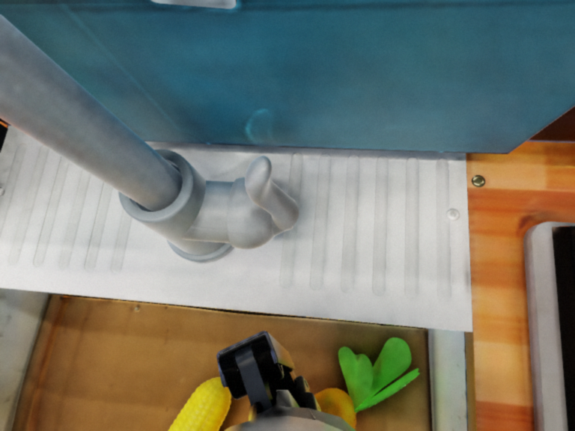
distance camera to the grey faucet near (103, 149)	0.121 m
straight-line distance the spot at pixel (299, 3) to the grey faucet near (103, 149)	0.073 m
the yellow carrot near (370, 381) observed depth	0.270 m
